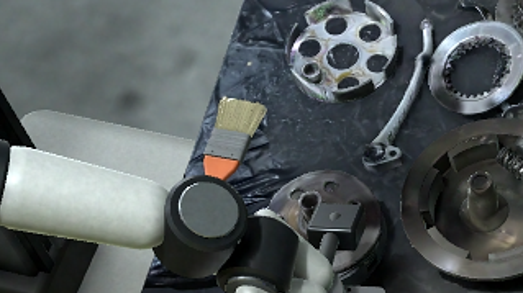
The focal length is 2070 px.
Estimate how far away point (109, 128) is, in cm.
266.1
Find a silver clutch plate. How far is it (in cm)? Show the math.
Position in the image: (384, 48)
Edge pixels: (284, 51), (396, 51)
Apparent size = 396 − 284 = 112 px
Physical size ≈ 11.0 cm
Depth = focal length × physical size ÷ apparent size = 2070 × 11.0 ÷ 112 = 203.3 cm
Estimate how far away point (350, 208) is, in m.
1.730
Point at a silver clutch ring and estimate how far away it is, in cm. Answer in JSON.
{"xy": [459, 43], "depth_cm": 193.6}
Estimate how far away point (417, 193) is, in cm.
184.8
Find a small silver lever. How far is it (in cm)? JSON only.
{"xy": [389, 156], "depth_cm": 189.3}
